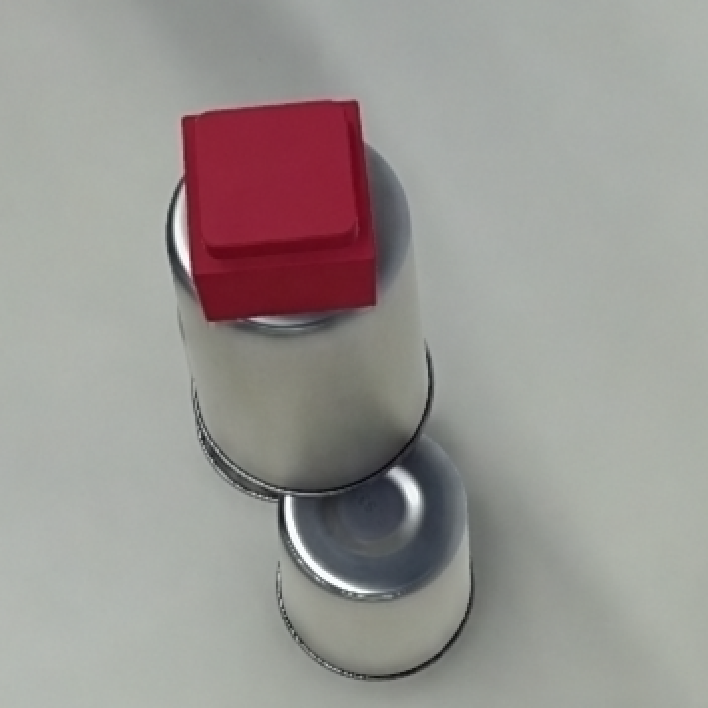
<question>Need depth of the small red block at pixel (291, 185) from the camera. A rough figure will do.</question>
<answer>Its depth is about 8 inches.</answer>
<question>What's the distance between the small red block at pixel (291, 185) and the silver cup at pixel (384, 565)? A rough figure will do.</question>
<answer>It comes to 5 inches.</answer>
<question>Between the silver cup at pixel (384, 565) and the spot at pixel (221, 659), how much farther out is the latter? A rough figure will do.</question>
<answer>I'd say 3 inches.</answer>
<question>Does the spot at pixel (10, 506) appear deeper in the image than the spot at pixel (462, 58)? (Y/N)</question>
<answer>N.</answer>
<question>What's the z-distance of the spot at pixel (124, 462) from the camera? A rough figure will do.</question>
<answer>I'd estimate 15 inches.</answer>
